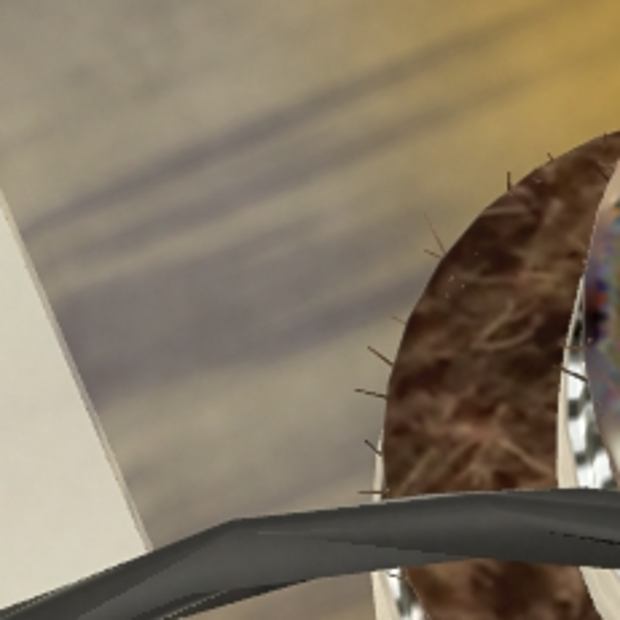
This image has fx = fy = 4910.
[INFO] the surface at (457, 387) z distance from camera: 598mm.
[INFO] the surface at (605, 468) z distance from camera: 561mm.
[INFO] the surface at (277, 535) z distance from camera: 393mm.
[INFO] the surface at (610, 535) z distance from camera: 394mm.
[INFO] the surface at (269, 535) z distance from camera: 393mm.
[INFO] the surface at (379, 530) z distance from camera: 393mm.
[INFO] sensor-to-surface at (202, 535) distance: 394mm.
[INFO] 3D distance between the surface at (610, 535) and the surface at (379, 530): 19mm.
